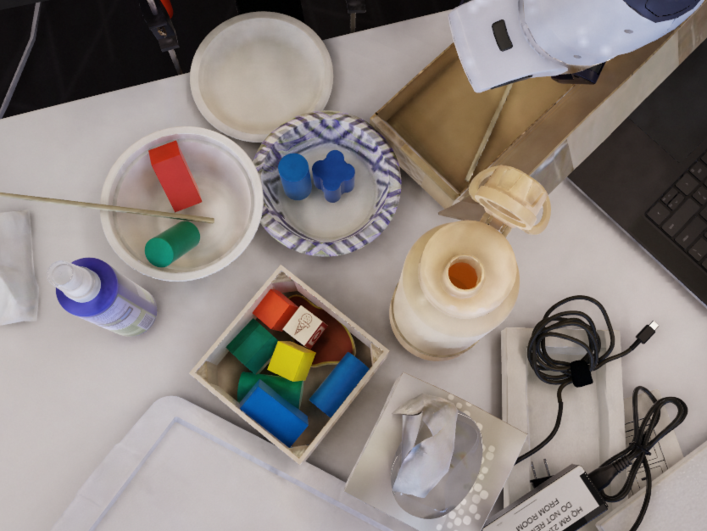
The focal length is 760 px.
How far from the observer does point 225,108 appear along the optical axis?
2.655 ft

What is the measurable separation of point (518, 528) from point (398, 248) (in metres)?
0.292

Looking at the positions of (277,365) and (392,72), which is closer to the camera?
(277,365)

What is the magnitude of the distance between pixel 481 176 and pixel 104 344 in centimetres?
41.7

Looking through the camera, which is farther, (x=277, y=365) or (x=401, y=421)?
(x=277, y=365)

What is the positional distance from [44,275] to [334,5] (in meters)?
1.104

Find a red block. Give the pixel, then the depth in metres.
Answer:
(175, 181), 0.744 metres

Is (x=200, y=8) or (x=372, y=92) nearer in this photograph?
(x=372, y=92)

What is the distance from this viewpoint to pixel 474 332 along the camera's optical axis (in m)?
0.563

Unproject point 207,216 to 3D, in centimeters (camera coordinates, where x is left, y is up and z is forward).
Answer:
(15.0, 5.0, 77.9)

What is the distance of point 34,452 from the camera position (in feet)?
2.416

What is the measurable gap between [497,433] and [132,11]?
1.400 m

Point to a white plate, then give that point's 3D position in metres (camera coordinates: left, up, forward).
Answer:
(242, 68), at (0.119, 0.213, 0.820)

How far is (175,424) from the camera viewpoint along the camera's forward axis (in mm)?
718

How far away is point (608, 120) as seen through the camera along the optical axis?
0.638 m

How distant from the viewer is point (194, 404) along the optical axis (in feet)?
2.446

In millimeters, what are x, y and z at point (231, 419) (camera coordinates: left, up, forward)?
(118, -150, 742)

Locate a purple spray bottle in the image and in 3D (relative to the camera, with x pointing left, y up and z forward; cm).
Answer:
(134, 310), at (19.8, -4.1, 69.2)

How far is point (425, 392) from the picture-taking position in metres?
0.618

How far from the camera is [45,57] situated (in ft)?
5.400
